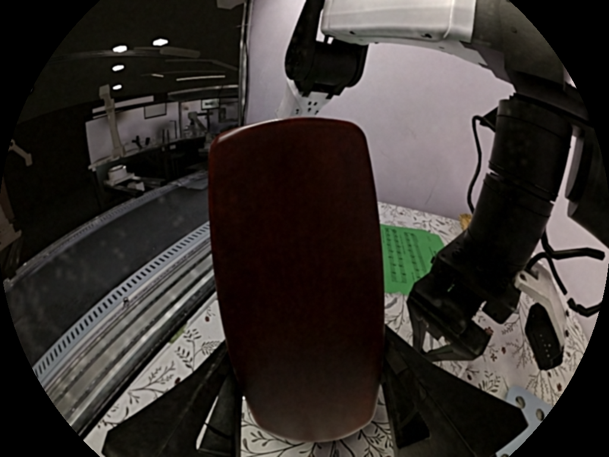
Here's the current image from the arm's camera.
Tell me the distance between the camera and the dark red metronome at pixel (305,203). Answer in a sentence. The depth is 49mm.
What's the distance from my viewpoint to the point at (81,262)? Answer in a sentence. It's 261mm away.
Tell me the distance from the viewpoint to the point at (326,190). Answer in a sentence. It's about 48mm away.
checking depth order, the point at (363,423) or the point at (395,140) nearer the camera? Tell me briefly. The point at (363,423).
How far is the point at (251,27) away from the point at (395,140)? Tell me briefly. Roughly 646mm.
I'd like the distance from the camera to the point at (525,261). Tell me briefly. Approximately 81mm.
